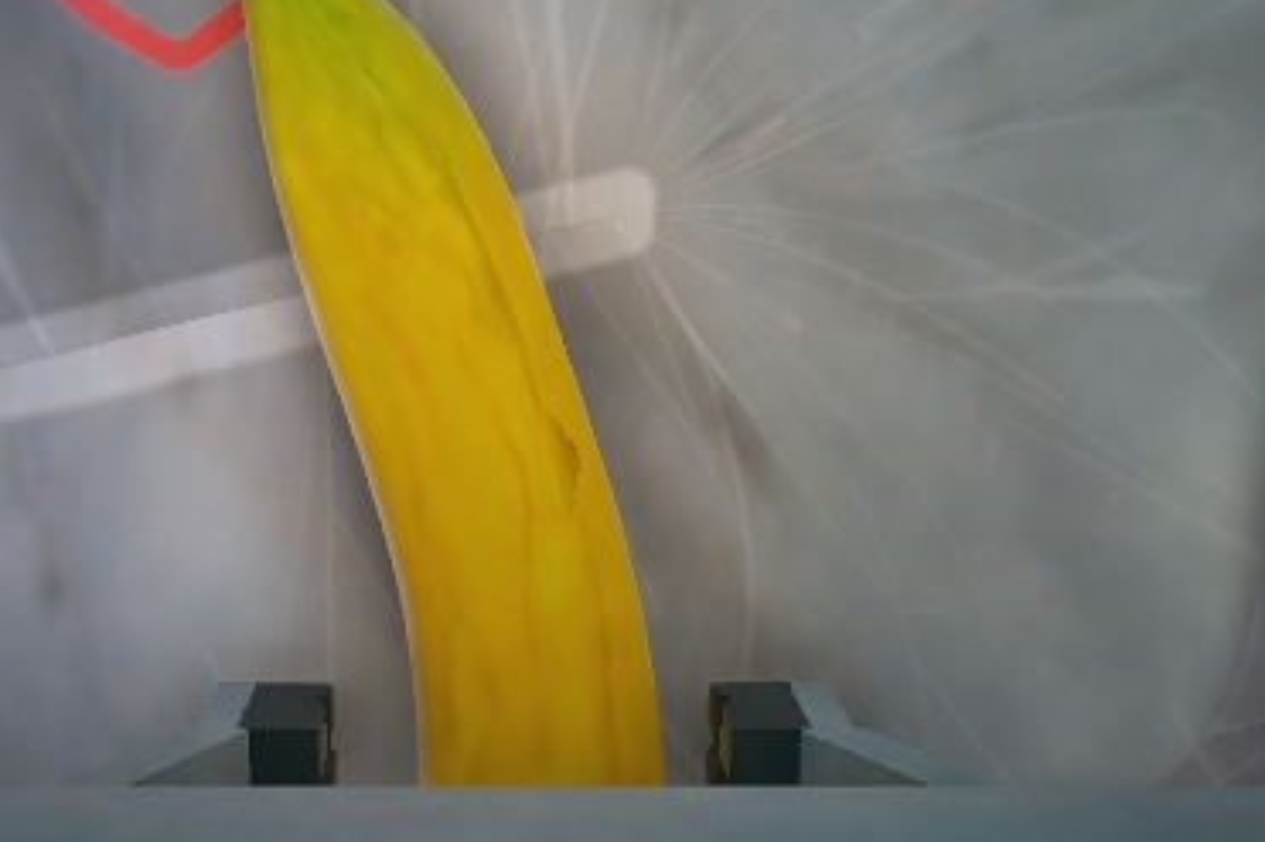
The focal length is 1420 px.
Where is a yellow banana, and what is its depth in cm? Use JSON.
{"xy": [502, 403], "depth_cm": 15.9}
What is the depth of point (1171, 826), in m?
0.12
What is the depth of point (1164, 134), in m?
0.18
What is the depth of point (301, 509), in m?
0.18
